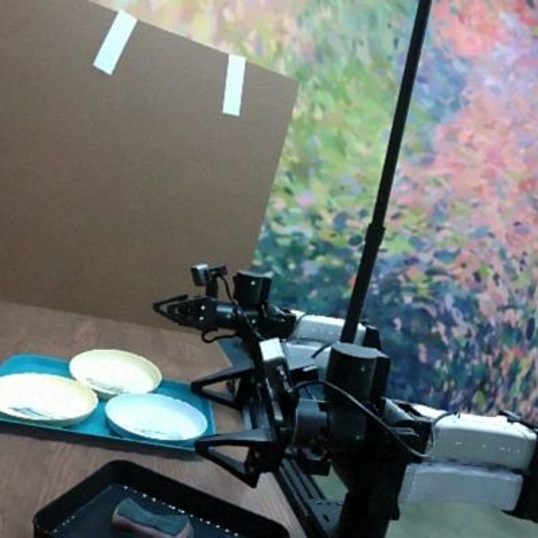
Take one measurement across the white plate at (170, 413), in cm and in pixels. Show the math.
Physical span ≈ 18.5 cm
Opposite edges: (105, 410), (206, 426)
Apparent span = √((206 − 105)² + (426 − 410)²) = 102 px
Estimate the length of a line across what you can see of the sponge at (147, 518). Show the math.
Physical span ≈ 9.5 cm
Opposite edges: (114, 512), (189, 526)
Apparent span = √((189 − 114)² + (526 − 512)²) = 76 px
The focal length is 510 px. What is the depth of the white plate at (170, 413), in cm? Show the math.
Depth = focal length × physical span / apparent span = 510 × 18.5 / 102 = 92.5 cm
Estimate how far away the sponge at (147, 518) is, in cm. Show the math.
Depth = focal length × physical span / apparent span = 510 × 9.5 / 76 = 63.8 cm
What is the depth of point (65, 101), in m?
1.409
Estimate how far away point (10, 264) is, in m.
1.438
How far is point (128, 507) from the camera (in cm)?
64.0
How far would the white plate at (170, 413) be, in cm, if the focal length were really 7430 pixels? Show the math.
Depth = focal length × physical span / apparent span = 7430 × 18.5 / 102 = 1347.6 cm
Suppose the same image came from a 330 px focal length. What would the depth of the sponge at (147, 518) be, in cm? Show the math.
Depth = focal length × physical span / apparent span = 330 × 9.5 / 76 = 41.2 cm
